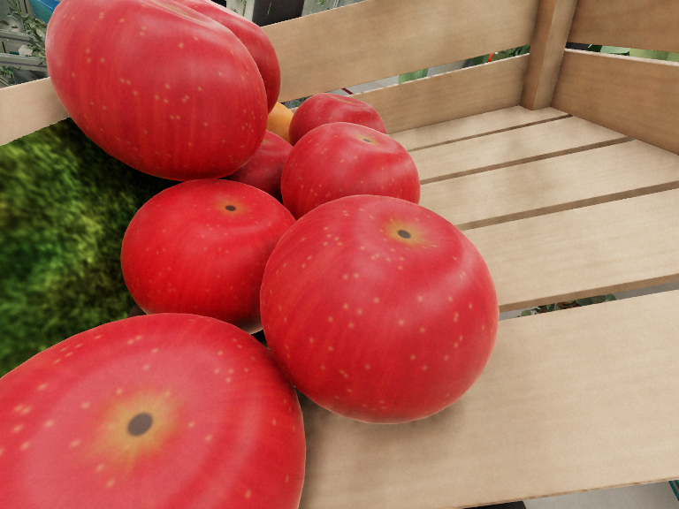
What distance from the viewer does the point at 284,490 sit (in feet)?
0.23

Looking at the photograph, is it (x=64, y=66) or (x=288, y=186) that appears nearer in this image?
(x=64, y=66)

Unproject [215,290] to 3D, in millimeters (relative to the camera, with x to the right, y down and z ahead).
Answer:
(-51, 15, 111)

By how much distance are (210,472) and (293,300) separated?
41mm

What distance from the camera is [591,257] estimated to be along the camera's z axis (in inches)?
6.16

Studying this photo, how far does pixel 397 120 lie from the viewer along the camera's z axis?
0.34 metres

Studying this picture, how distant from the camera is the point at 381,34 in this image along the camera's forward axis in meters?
0.29

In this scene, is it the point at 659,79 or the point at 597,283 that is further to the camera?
the point at 659,79

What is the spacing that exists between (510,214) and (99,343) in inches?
9.09

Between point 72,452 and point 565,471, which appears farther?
point 565,471

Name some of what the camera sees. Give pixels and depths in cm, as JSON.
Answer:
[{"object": "apple", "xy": [365, 335], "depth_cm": 7.0}]

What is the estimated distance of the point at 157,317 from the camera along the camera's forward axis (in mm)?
83

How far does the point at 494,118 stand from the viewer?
32.8cm

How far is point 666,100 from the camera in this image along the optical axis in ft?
0.69

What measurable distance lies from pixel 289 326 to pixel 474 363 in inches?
2.12

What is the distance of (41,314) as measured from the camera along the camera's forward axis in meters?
0.10

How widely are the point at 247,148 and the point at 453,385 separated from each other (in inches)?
5.33

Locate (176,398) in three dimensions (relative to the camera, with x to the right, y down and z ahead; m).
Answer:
(-0.040, 0.035, 0.066)
